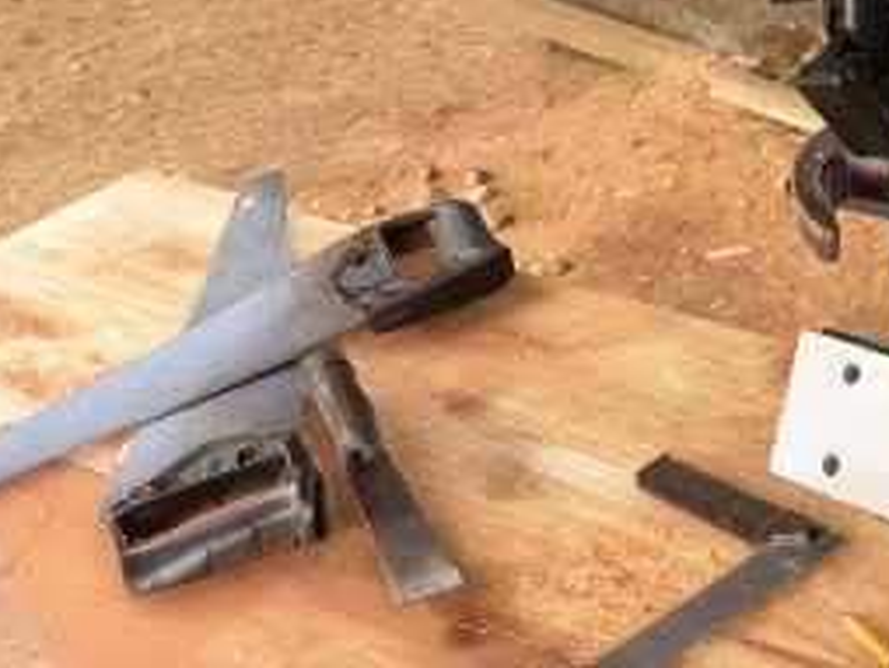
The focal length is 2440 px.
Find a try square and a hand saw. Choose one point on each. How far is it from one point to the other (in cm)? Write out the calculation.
Try square: at (663, 638), depth ≈ 123.7 cm
Hand saw: at (239, 442), depth ≈ 145.3 cm
Gap in the image plane ≈ 25.6 cm
Depth gap = 145.3 - 123.7 = 21.6 cm
Total distance = √(gap in the image plane² + depth gap²) = √(25.6² + 21.6²) = 33.5 cm
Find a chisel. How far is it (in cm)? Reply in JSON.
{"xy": [323, 386], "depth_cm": 148.9}
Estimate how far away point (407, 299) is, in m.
1.58
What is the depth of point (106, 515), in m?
1.40
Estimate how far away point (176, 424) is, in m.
1.51
